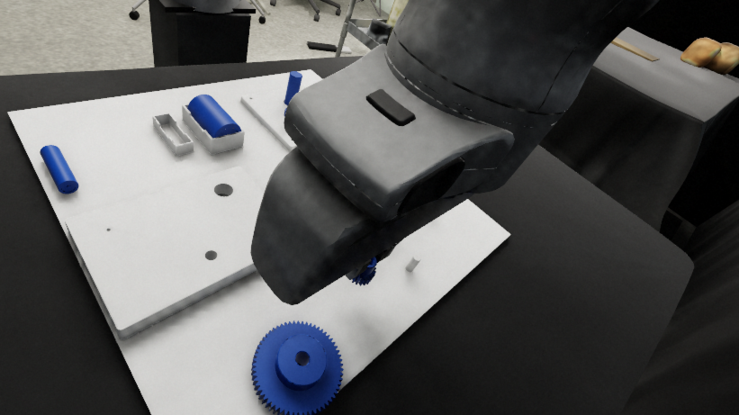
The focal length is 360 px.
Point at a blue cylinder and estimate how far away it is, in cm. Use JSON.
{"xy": [64, 180], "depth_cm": 29.0}
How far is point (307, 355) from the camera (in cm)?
24.0
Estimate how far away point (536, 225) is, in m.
0.455
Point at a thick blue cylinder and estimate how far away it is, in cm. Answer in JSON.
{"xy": [218, 116], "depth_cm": 37.1}
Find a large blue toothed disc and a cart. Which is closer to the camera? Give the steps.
Large blue toothed disc: at (301, 393), depth ~ 23.1 cm
Cart: at (351, 26), depth ~ 165.1 cm
Depths: 23.1 < 165.1
Answer: large blue toothed disc
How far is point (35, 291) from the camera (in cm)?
24.6
